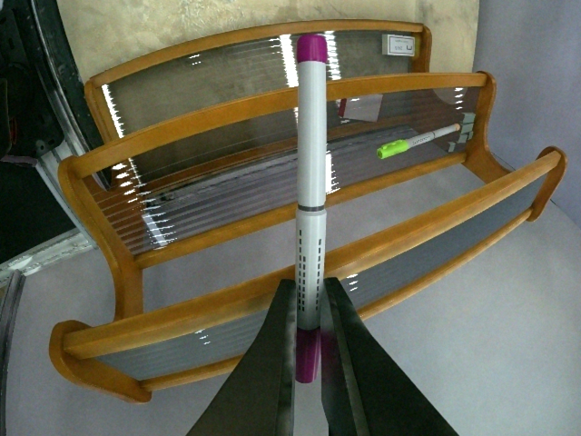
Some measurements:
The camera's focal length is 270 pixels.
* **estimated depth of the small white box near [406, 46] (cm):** 33.8
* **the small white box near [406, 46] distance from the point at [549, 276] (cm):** 41.6
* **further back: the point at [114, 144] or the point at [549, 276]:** point at [549, 276]
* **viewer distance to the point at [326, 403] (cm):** 7.5
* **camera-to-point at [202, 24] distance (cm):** 25.4
